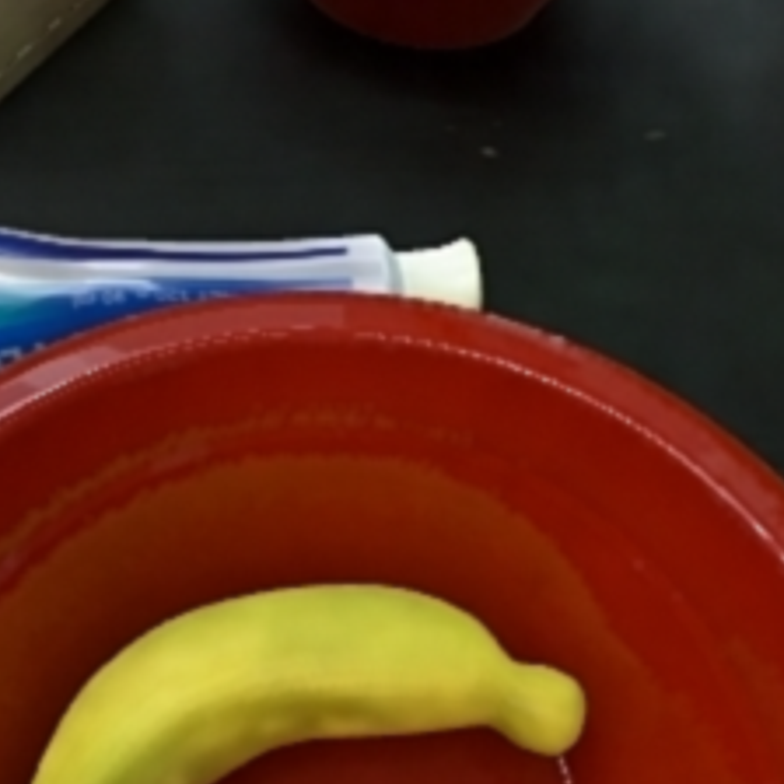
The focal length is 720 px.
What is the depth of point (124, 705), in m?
0.11
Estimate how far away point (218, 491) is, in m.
0.14
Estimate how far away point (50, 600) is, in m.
0.12
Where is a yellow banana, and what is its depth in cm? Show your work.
Location: (330, 687)
Endpoints: (35, 775), (499, 647)
Span in pixels = √((499 - 35)² + (775 - 647)²) = 481 px
Real span ≈ 7.9 cm
Depth = focal length × real span / span in pixels = 720 × 7.9 / 481 = 11.8 cm
